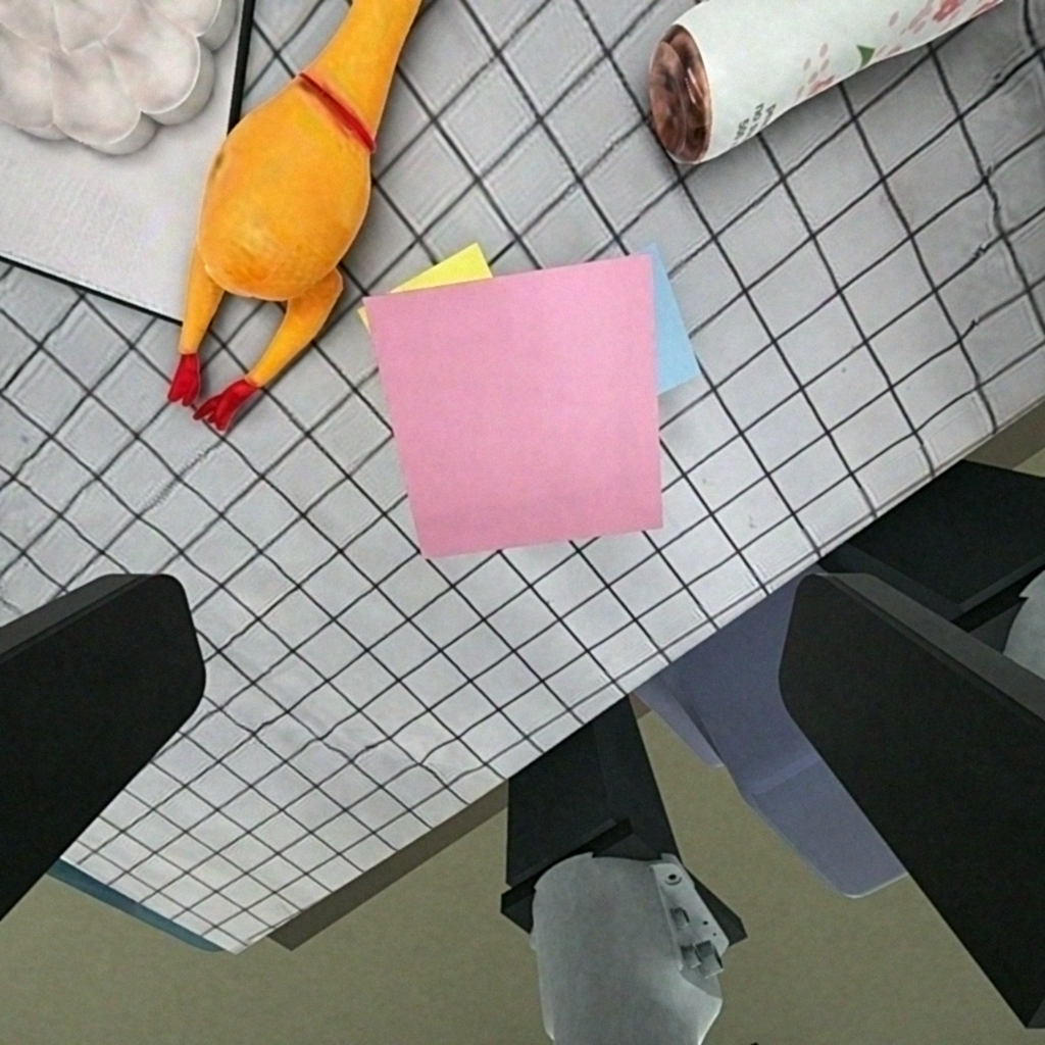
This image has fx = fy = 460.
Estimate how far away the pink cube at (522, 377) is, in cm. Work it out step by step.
Real span: about 7.0 cm
Endpoints: (506, 274), (548, 542)
Span in pixels = sqrt((548 - 506)^2 + (542 - 274)^2) = 271 px
Depth = focal length * real span / span in pixels = 460 * 7.0 / 271 = 11.9 cm
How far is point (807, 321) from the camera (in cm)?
30.8
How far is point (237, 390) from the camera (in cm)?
30.5
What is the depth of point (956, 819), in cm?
4.1
